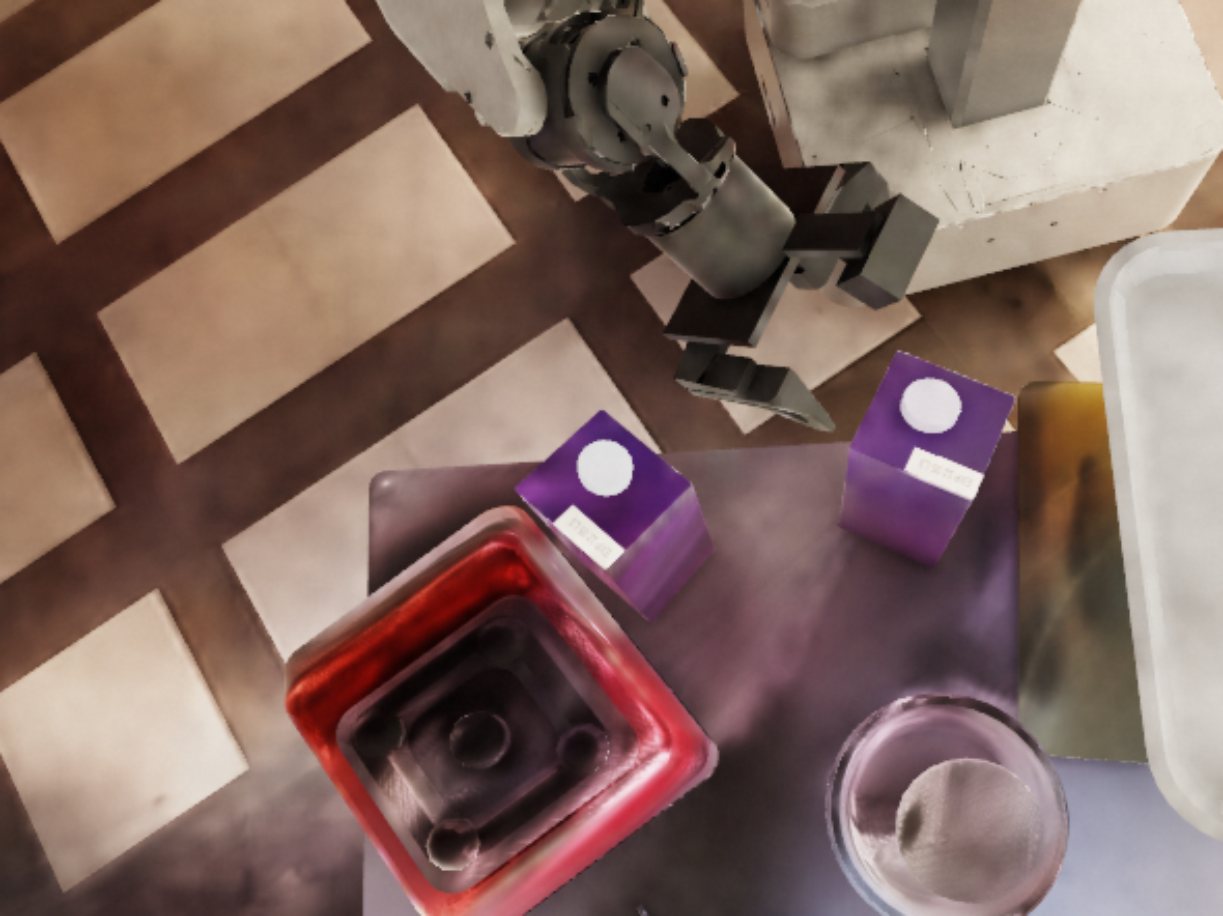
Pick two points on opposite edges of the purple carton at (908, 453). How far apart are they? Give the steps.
True span ≈ 7.4 cm
Endpoints: (856, 431), (980, 484)
Span in pixels = sqrt((980 - 856)^2 + (484 - 431)^2) = 135 px
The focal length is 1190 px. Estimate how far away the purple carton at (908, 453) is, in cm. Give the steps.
Distance from the camera = focal length * true span / span in pixels = 1190 * 7.4 / 135 = 65.2 cm
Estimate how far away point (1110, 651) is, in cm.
81.6
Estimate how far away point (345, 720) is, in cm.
71.1
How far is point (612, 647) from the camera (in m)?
0.729
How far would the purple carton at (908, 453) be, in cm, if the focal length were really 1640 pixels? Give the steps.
Distance from the camera = focal length * true span / span in pixels = 1640 * 7.4 / 135 = 89.9 cm
